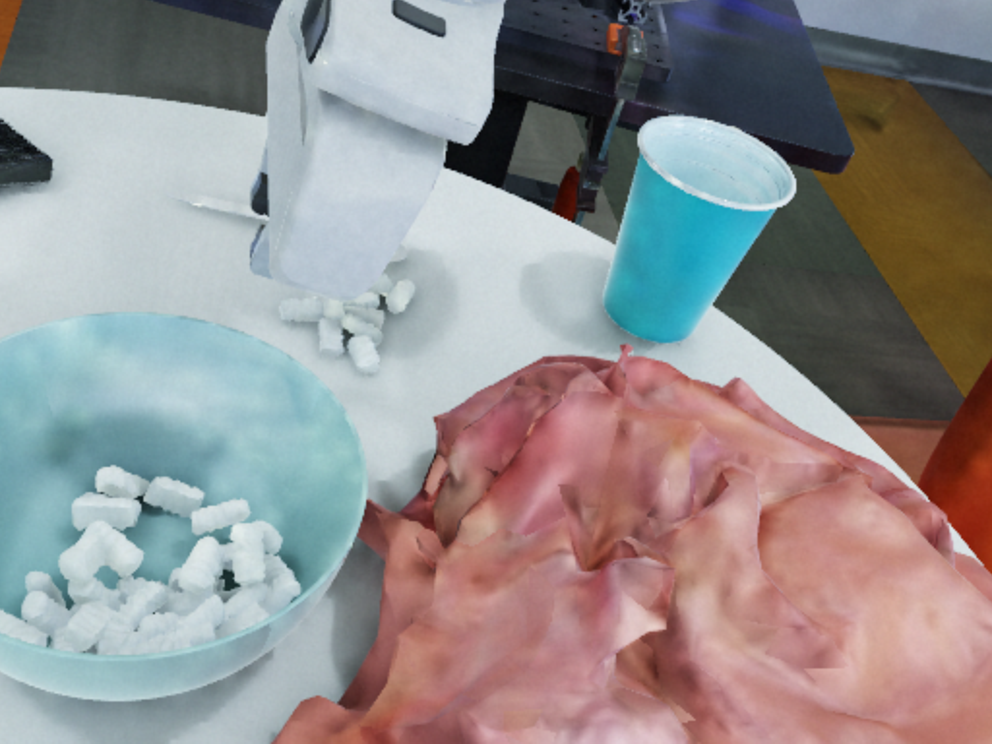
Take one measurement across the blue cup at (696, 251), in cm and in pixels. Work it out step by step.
Actual span ≈ 13.4 cm
Opposite edges: (677, 342), (724, 126)
Apparent span = √((724 - 677)² + (342 - 126)²) = 221 px
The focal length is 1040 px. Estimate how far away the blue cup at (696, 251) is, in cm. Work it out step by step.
Distance = focal length · actual span / apparent span = 1040 · 13.4 / 221 = 63.1 cm
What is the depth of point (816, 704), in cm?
39.3
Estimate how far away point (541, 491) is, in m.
0.429
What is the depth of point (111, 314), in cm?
44.5
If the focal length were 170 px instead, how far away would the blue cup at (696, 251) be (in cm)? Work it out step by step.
Distance = focal length · actual span / apparent span = 170 · 13.4 / 221 = 10.3 cm
